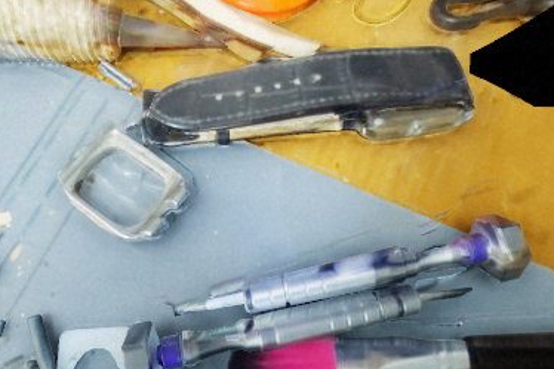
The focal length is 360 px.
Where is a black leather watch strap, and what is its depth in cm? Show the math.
Position in the image: (236, 108)
Endpoints: (142, 102), (471, 90)
Apparent size = sqrt((471 - 142)**2 + (102 - 90)**2) = 329 px
Physical size ~ 11.4 cm
Distance = focal length * physical size / apparent size = 360 * 11.4 / 329 = 12.5 cm
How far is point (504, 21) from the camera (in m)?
0.151
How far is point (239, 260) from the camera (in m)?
0.124
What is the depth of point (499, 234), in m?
0.109
